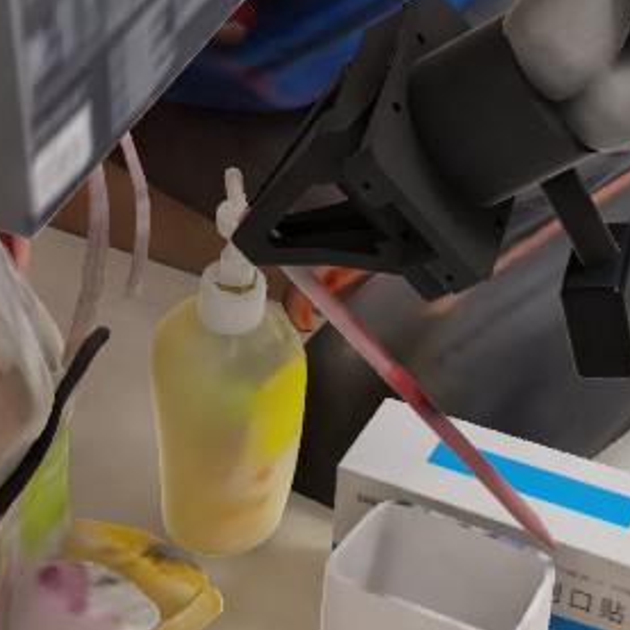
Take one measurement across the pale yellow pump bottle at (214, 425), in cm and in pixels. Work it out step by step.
Actual size ≈ 6.7 cm
Opposite edges: (156, 425), (301, 425)
Size in pixels = 301 − 156 = 145 px
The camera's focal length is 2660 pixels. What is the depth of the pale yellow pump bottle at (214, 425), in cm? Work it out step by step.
Depth = focal length × actual size / size in pixels = 2660 × 6.7 / 145 = 122.9 cm
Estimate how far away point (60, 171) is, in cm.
89.1
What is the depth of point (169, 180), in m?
1.305
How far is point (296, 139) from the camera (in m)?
0.945
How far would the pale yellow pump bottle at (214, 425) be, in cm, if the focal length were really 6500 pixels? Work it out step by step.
Depth = focal length × actual size / size in pixels = 6500 × 6.7 / 145 = 300.3 cm
